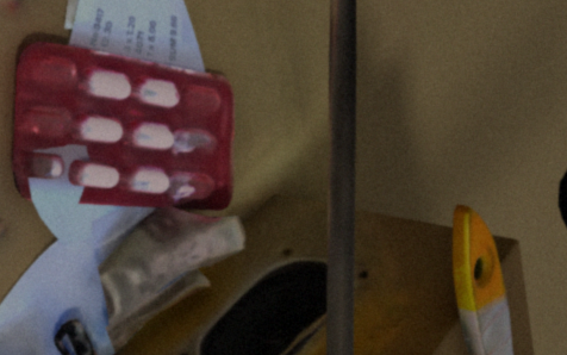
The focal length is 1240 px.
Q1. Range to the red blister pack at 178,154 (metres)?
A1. 0.455 metres

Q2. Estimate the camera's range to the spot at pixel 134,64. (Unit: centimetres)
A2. 43.1 centimetres

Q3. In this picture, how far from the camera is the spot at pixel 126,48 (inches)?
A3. 16.9 inches

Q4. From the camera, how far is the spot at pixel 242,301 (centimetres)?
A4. 45.9 centimetres

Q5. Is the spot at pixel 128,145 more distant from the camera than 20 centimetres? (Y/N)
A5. Y

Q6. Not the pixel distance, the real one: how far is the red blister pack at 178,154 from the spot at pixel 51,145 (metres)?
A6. 0.062 metres

